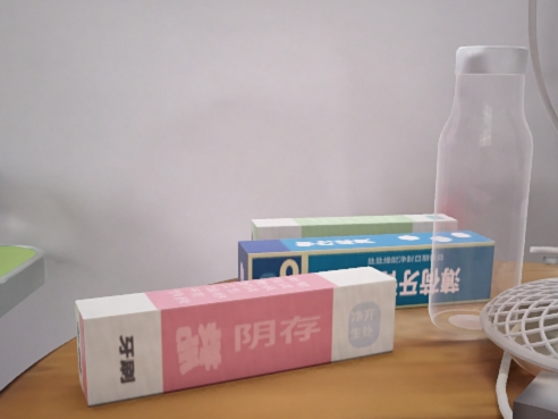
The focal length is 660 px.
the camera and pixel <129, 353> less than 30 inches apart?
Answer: yep
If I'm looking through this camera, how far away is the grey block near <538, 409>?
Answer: about 12.9 inches
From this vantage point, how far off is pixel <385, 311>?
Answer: about 17.3 inches
